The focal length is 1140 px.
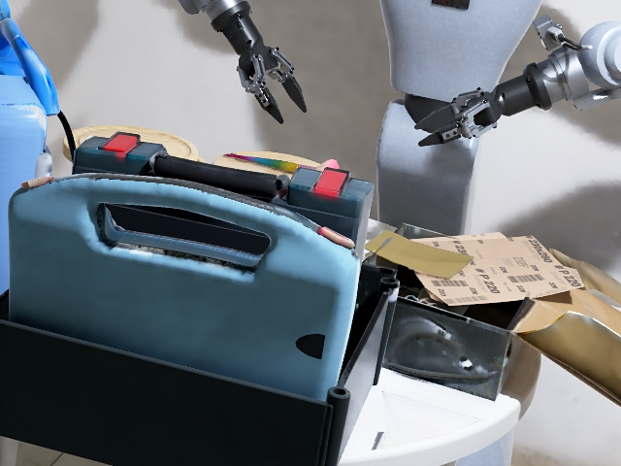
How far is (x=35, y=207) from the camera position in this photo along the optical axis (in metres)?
1.073

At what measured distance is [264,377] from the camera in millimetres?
1087

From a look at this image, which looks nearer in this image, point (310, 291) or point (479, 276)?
point (310, 291)

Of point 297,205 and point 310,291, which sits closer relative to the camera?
point 310,291

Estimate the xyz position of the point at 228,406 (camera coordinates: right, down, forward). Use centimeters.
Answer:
(-7.8, 16.4, 107.4)

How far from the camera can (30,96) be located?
1.238 meters

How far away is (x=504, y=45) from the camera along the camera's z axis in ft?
6.055

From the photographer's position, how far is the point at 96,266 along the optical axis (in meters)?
1.083

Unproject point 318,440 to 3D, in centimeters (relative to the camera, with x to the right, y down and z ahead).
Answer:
(0.8, 19.4, 106.3)

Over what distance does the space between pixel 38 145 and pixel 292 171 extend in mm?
651

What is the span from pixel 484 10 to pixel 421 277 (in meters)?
0.530

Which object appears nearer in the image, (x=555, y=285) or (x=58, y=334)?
(x=58, y=334)

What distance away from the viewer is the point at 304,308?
1.054 meters

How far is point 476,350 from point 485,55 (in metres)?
0.661

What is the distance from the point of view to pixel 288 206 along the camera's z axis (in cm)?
119.0

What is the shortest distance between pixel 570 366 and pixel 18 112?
69.5 centimetres

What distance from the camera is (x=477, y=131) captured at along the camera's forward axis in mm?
1587

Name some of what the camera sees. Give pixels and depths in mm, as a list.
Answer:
- brown sandpaper sheets (482,277): 1508 mm
- gold sandpaper square (401,245): 1570 mm
- rainbow handled pink brush (290,166): 1825 mm
- sandpaper sheet (463,237): 1628 mm
